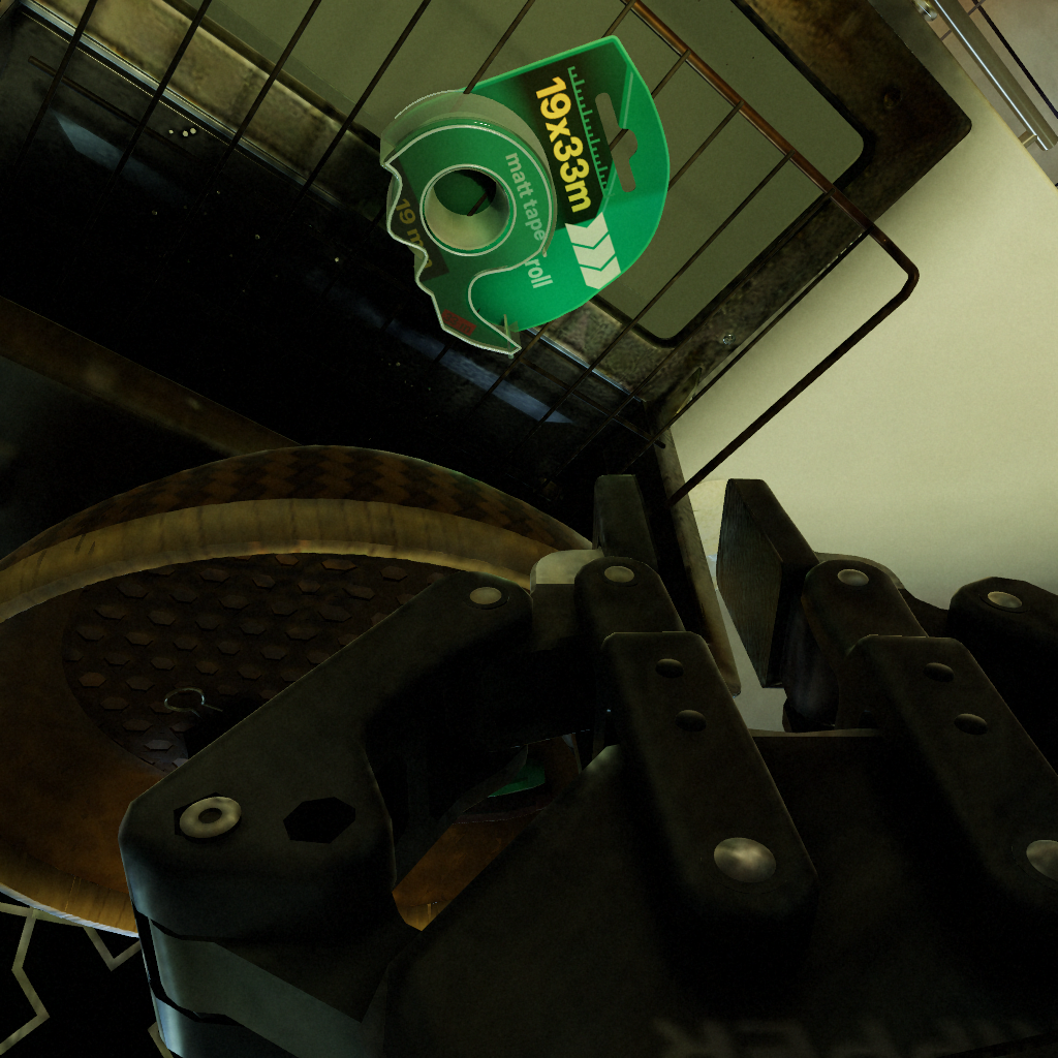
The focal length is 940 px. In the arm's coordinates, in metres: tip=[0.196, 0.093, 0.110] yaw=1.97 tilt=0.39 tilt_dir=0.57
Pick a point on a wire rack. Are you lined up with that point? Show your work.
Wire rack: at (823, 366)
Spot straight below the gripper: (556, 80)
Error right in the picture ≈ 0.117 m
Error up in the picture ≈ -0.110 m
Picture right, in the arm's axes = (cos(yaw), sin(yaw)) = (cos(1.97), sin(1.97)) = (-0.389, 0.921)
Picture up, in the arm's axes = (-sin(yaw), cos(yaw)) = (-0.921, -0.389)
Move = error right × picture right + error up × picture up = 0.117 × (-0.389, 0.921) + (-0.110) × (-0.921, -0.389) = (0.056, 0.151) m
Target = tip + move = (0.196, 0.093) + (0.056, 0.151) = (0.252, 0.244) m
Distance to move = √(0.056² + 0.151²) = 0.161 m
Lined up (within 0.02 m)? 0.161 ≥ 0.02, so no
